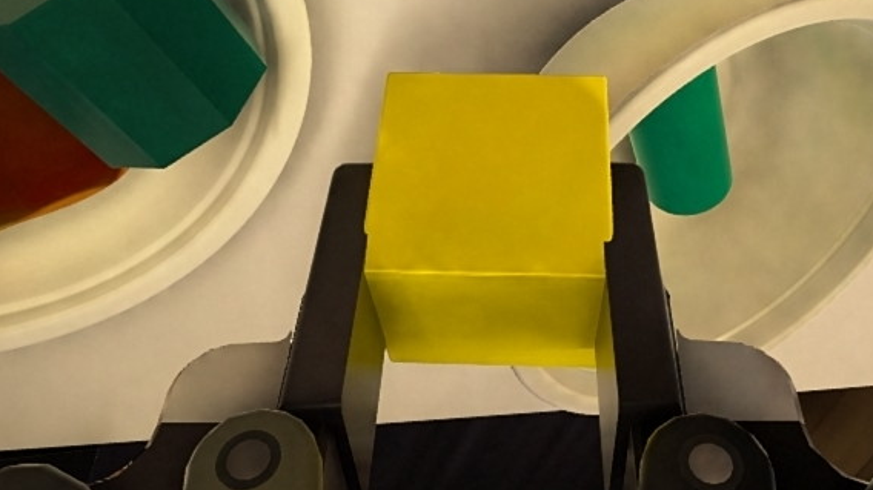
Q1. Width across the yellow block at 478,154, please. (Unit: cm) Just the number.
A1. 3.0

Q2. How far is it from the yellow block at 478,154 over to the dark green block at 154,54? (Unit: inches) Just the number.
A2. 3.0

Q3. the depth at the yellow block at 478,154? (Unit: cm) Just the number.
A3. 10.7

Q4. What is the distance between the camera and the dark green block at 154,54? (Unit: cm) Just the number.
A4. 15.1

